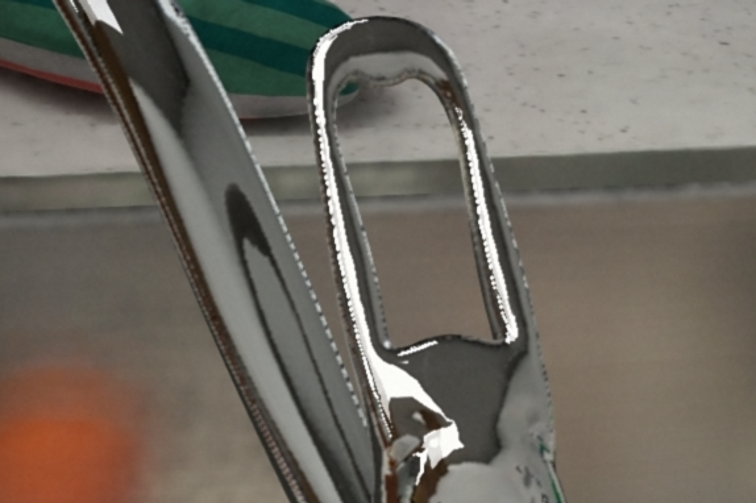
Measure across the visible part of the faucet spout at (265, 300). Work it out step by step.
True size: about 2.4 cm
Edges: (209, 327), (309, 280)
Size in the image = sqrt((309 - 209)^2 + (327 - 280)^2) = 110 px
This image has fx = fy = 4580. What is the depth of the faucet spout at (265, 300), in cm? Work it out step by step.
Distance from the camera = focal length * true size / size in the image = 4580 * 2.4 / 110 = 99.9 cm
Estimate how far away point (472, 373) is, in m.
0.893
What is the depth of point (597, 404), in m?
1.273
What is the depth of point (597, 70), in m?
1.278
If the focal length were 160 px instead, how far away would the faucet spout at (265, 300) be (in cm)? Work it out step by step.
Distance from the camera = focal length * true size / size in the image = 160 * 2.4 / 110 = 3.5 cm
